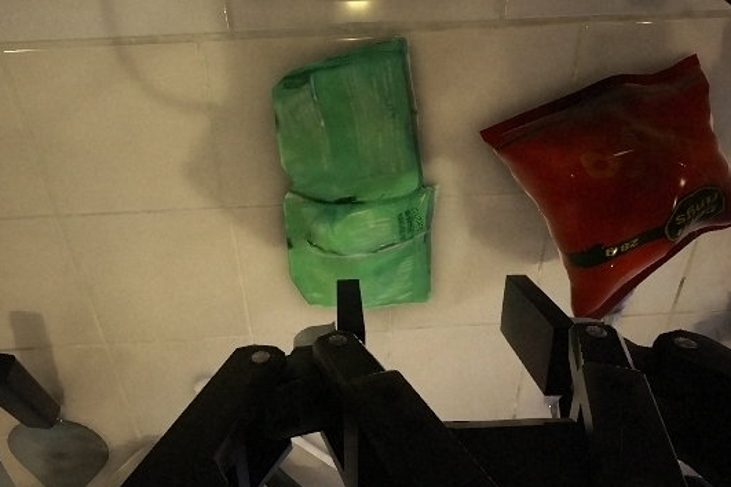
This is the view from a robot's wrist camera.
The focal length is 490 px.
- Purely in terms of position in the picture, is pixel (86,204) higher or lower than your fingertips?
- higher
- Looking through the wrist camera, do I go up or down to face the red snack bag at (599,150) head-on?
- up
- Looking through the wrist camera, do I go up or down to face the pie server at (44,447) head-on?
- down
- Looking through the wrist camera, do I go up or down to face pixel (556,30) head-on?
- up
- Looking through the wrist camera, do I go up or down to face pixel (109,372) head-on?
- down
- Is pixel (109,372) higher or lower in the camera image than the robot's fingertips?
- lower
